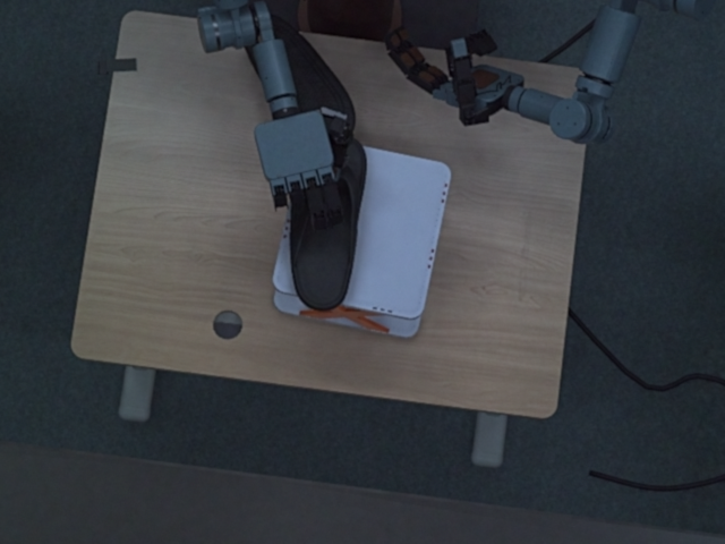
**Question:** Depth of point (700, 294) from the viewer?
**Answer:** 4.36m

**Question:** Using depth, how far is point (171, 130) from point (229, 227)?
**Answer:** 0.19m

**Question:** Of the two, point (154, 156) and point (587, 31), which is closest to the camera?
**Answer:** point (154, 156)

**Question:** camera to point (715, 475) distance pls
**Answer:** 4.29m

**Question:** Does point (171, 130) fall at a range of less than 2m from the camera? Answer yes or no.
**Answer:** no

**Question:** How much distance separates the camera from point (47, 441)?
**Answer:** 4.27m

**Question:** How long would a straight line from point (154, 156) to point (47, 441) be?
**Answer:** 0.75m

